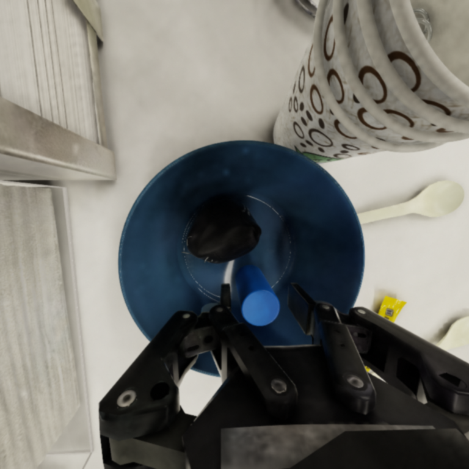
Shift needed to aim at the surface at x=281, y=305, excluding any forward motion? Reply in plain English.
Answer:
Getting the TCP in line with the surface at x=281, y=305 takes 1.1 inches right and 0.9 inches down.
Quick check: fingertips to the surface at x=294, y=281, along the approach axis, how far? Reply in plain English.
Answer:
Counting only the direction the gripper points, the surface at x=294, y=281 is ahead of the jaw tips by 1.2 inches.
How far from the tips of my gripper is the surface at x=236, y=190? Reply in plain English.
Answer:
The distance from the fingertips to the surface at x=236, y=190 is 3.8 inches.
Looking at the gripper, is the surface at x=294, y=281 off to its left or its right? Reply in plain English.
Answer:
To center on the surface at x=294, y=281, the arm must translate right.
